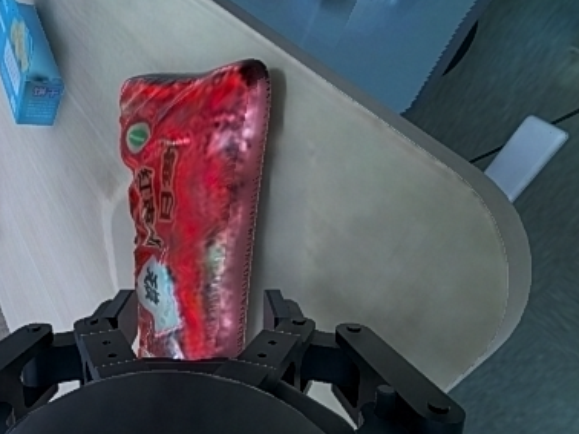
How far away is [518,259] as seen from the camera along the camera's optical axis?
0.581ft

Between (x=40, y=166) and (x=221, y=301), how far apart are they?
402mm

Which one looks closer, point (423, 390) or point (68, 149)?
point (423, 390)

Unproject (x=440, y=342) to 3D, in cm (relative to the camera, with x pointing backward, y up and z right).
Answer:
(-18.7, -5.2, 6.0)

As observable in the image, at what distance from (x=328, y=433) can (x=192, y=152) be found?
6.73 inches

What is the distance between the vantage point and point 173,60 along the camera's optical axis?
298mm

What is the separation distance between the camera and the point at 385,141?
0.650 feet

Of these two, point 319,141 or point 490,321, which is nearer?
point 490,321

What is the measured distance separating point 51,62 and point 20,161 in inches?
7.98

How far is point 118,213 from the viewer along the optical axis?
14.89 inches

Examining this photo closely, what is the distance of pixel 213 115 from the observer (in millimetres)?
225

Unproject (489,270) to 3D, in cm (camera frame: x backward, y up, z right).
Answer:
(-17.3, -2.1, 7.1)

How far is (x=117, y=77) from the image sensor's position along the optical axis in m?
0.355

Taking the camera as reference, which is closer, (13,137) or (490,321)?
(490,321)

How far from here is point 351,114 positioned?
208 mm

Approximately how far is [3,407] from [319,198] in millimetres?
161

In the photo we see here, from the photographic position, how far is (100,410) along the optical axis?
2.27 inches

